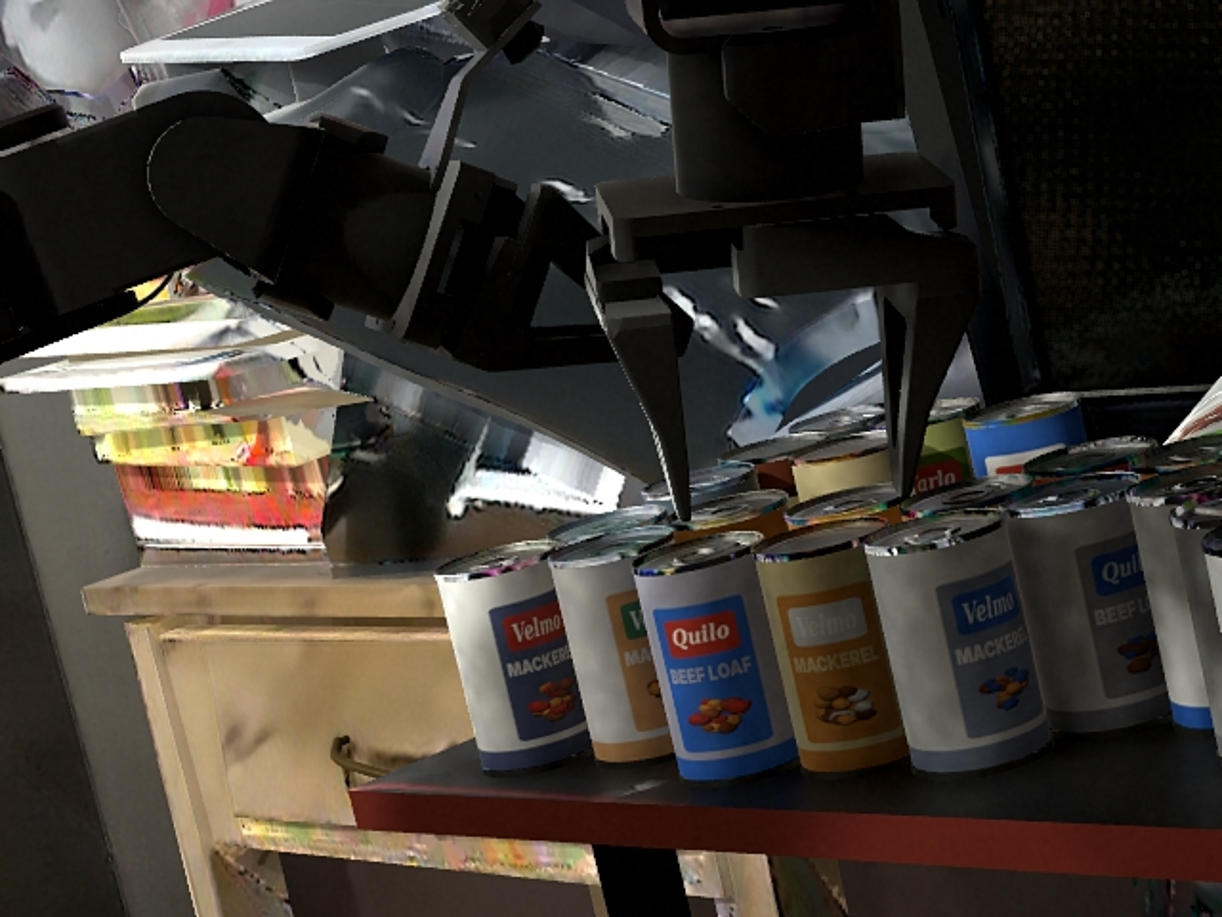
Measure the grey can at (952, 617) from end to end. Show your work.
True size ≈ 10.2 cm
Opposite edges: (930, 513), (986, 775)
Apparent size = √((986 - 930)² + (775 - 513)²) = 268 px
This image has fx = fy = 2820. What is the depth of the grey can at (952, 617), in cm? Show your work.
Depth = focal length × true size / apparent size = 2820 × 10.2 / 268 = 107.3 cm
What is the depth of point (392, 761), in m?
1.617
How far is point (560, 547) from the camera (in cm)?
119.6
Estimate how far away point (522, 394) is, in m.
1.469
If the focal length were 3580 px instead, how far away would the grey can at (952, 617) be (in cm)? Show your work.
Depth = focal length × true size / apparent size = 3580 × 10.2 / 268 = 136.3 cm
